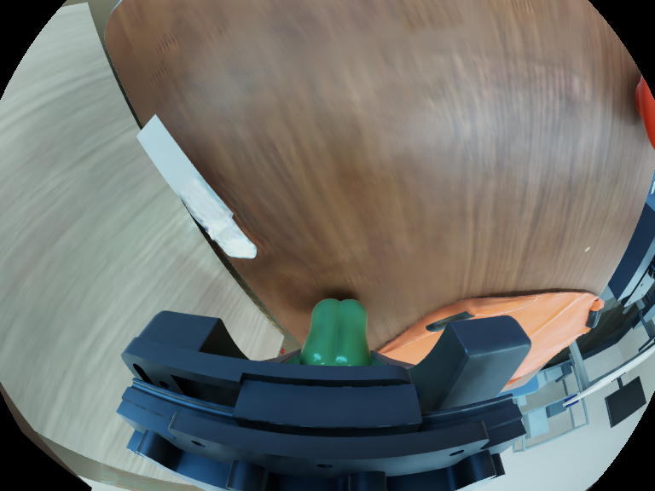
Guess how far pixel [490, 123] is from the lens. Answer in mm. I'd estimate 83 millimetres.
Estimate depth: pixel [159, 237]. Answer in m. Approximately 0.11 metres.
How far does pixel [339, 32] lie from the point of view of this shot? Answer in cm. About 7 centimetres.
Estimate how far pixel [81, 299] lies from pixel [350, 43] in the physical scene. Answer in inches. It's about 6 inches.
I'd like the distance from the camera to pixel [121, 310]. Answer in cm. It's about 9 centimetres away.
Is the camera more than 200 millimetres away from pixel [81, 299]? no
